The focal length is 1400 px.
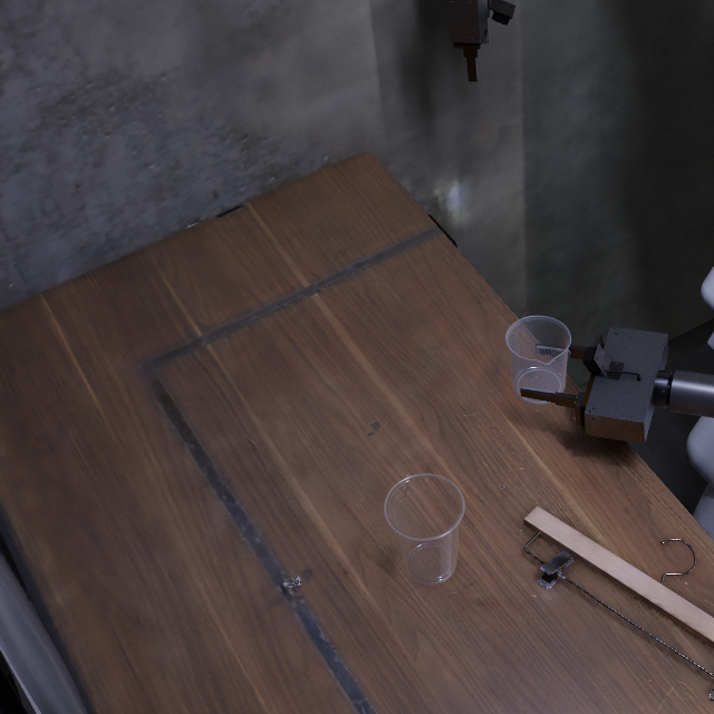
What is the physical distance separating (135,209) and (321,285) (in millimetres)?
300

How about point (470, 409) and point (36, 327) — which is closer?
point (470, 409)

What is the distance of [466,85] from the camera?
2.23 m

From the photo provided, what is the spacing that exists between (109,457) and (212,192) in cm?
47.3

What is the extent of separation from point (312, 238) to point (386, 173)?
173 mm

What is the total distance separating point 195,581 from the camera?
5.657ft

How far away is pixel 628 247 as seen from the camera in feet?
8.91

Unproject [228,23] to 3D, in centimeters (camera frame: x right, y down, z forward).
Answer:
(-17.8, -46.0, 193.6)

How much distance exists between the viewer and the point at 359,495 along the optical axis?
1783mm

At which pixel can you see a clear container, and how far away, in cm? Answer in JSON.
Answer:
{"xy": [428, 520], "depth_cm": 169.7}

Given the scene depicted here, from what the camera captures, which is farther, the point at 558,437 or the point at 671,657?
the point at 558,437

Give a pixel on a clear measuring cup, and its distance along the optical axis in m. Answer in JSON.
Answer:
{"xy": [544, 373], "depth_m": 1.737}

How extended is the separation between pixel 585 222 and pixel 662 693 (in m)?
1.21

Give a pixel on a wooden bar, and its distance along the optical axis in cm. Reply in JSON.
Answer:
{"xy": [679, 615], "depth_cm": 161.1}

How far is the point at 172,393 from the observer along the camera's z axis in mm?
1927

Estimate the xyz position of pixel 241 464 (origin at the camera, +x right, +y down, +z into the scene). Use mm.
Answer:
(-151, 141, 1834)

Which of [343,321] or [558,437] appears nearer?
[558,437]

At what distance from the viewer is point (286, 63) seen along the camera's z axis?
2.03 metres

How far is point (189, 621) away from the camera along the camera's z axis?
1.69m

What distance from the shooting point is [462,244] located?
2475 millimetres
